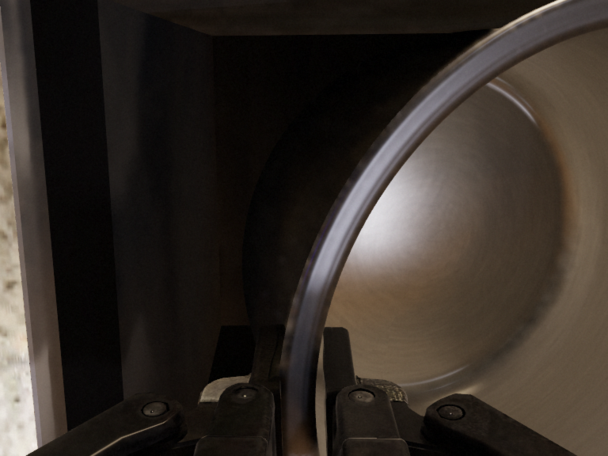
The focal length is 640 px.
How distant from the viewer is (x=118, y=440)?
0.121 meters

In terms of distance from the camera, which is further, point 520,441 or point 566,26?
point 566,26

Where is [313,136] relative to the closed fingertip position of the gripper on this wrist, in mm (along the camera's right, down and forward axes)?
(3, -66, 22)

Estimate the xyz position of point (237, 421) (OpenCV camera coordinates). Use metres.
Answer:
(-0.013, 0.038, 0.127)

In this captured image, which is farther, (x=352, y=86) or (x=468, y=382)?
(x=468, y=382)

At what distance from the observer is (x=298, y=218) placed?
18.5cm

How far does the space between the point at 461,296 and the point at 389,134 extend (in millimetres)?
183

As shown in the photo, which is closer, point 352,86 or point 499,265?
point 352,86

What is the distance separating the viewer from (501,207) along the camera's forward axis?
300mm

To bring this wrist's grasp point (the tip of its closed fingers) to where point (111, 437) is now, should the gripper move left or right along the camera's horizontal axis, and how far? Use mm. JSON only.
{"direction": "left", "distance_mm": 37}

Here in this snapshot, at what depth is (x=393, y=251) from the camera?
28.8 cm

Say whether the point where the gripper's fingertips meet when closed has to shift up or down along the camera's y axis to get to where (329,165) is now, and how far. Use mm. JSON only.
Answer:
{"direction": "up", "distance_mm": 55}

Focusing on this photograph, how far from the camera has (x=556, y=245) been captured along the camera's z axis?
0.315 meters

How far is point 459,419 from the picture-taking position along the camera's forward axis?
12.9 centimetres

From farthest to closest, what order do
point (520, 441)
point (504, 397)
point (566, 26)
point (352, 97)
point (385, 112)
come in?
point (504, 397)
point (352, 97)
point (385, 112)
point (566, 26)
point (520, 441)

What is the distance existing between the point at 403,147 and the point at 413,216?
14.7 cm

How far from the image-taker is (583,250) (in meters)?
0.310

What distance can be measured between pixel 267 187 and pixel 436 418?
0.378 feet

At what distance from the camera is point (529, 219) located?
1.005ft

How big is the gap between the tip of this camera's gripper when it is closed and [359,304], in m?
0.110

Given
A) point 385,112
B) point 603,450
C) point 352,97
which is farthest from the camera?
point 603,450

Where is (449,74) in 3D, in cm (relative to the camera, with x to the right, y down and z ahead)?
(3.2, -3.4, 14.1)

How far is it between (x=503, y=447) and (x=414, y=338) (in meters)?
0.187

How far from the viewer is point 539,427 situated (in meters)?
0.285

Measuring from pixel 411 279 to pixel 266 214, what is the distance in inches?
4.17

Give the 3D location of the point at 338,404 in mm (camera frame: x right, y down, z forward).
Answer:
(7, 37, 135)

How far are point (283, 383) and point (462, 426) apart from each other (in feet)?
0.142
